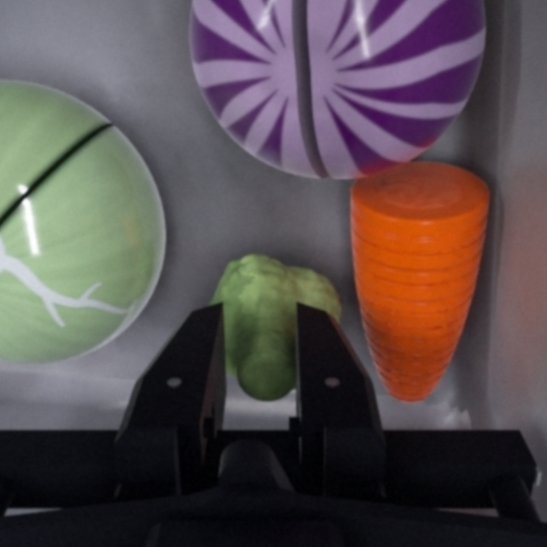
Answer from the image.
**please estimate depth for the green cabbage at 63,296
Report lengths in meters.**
0.15 m.

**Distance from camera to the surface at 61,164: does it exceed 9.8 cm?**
Yes.

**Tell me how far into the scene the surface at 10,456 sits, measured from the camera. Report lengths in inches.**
5 in.

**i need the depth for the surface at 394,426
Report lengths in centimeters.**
20 cm.

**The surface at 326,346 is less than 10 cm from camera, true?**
No.

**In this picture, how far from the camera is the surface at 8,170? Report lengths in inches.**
6 in.

